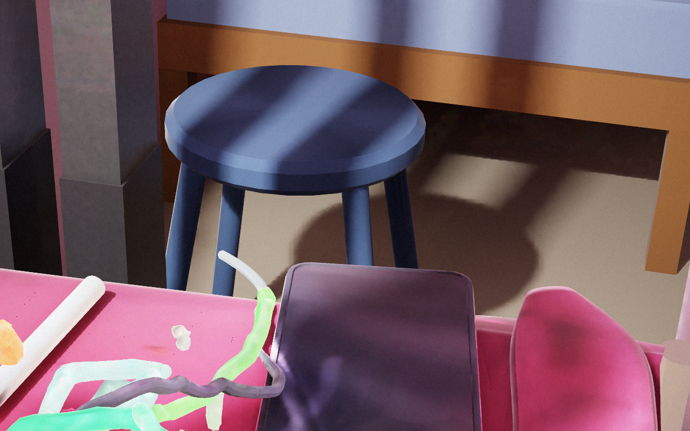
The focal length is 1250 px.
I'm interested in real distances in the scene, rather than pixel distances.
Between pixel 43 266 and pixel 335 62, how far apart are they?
1.040 metres

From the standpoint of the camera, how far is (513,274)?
201.5 cm

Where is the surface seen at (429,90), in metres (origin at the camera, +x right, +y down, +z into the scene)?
(0.135, -0.198, 1.984)

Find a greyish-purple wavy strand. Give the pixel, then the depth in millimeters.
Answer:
(220, 387), 387 millimeters

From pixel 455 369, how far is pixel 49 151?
24.47 inches

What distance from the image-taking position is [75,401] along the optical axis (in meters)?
0.457

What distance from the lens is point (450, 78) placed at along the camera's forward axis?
1967mm

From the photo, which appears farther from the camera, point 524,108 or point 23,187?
point 524,108

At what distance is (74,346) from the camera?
488 millimetres

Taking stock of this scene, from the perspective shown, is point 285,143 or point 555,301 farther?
point 285,143

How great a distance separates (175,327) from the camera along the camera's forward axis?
14.80 inches

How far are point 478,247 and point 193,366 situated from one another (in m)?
1.634

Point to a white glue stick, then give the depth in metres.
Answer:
(85, 300), 0.502 metres

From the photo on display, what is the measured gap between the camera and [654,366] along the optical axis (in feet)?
1.610

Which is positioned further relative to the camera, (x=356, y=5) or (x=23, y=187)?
(x=356, y=5)

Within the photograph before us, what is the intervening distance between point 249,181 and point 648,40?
2.718 ft

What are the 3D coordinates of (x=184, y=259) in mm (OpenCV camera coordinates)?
(-183, 51, 1424)

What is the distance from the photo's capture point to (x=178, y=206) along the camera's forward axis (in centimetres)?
140.1

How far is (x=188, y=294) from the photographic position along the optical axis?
1.724ft
